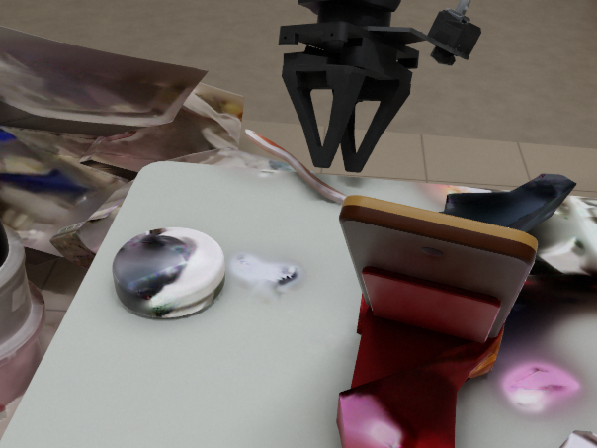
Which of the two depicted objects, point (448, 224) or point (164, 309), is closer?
point (448, 224)

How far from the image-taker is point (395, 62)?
21.76 inches

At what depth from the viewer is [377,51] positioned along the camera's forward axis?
0.529 metres

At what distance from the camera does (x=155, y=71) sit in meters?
1.774

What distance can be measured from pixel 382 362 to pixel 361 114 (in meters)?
2.033

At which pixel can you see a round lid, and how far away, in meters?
(188, 261), 0.473 meters

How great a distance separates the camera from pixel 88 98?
1.675m

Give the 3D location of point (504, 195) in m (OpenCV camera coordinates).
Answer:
(0.150, -0.021, 0.517)

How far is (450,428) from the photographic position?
0.384 metres

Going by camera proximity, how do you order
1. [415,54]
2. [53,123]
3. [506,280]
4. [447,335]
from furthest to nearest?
[53,123] → [415,54] → [447,335] → [506,280]

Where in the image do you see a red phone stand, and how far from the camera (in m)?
(380, 431), 0.381 m

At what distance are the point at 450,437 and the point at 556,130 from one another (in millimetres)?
2144

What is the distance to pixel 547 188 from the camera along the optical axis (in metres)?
0.518

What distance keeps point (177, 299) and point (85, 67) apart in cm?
150.6

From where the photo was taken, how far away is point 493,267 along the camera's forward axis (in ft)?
0.932

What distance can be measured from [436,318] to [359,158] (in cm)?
21.6

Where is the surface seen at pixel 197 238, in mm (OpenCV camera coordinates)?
(-68, 10, 492)

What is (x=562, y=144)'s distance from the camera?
89.09 inches

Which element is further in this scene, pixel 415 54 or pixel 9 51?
pixel 9 51
